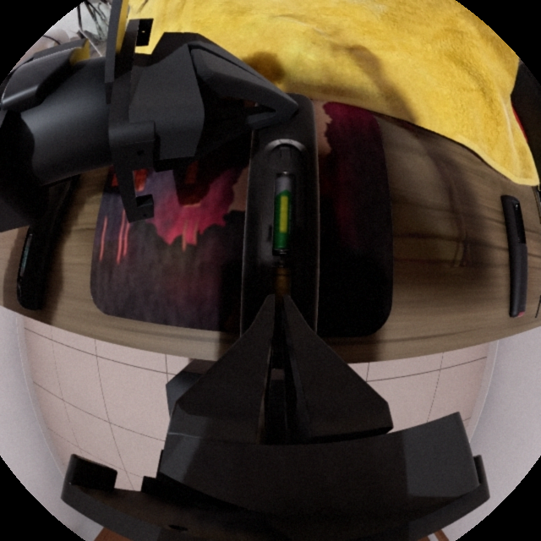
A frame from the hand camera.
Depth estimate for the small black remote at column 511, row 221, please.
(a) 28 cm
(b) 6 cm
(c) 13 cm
c
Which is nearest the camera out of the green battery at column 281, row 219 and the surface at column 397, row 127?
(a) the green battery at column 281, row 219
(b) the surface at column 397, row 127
a
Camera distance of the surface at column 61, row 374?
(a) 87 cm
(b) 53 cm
a
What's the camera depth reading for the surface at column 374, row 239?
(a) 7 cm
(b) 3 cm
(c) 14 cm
c
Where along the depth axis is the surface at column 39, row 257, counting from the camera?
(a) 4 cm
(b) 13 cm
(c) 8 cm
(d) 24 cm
b
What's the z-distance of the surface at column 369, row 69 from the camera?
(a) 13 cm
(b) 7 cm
a
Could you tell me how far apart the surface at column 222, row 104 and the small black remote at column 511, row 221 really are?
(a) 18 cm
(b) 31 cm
b
